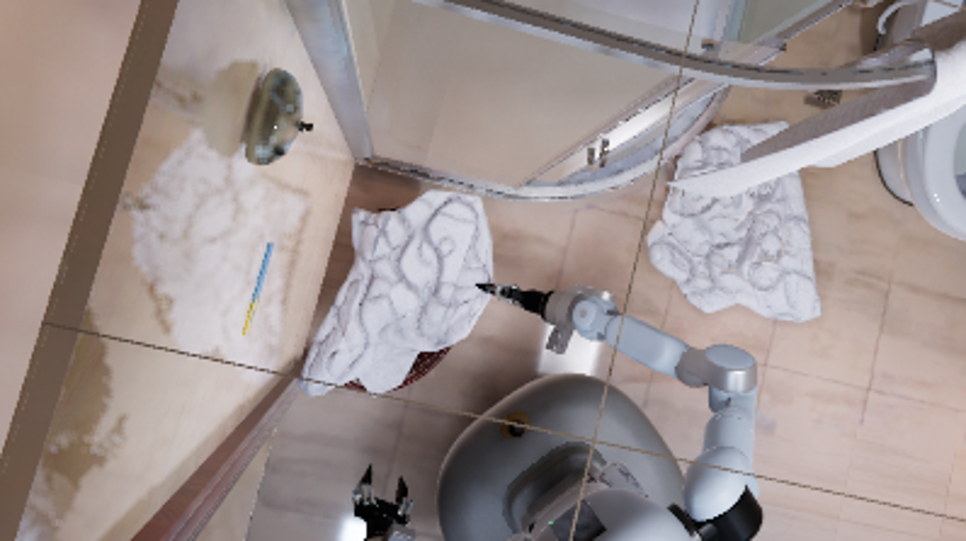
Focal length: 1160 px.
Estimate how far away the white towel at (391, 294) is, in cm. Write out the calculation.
Actual span ~ 30.0 cm
Edges: (345, 279), (475, 321)
Apparent span = sqrt((475 - 345)**2 + (321 - 279)**2) = 137 px
Depth = focal length * actual span / apparent span = 1160 * 30.0 / 137 = 254.0 cm
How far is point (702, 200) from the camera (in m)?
3.05
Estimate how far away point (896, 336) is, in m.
3.23
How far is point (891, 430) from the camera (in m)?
3.21
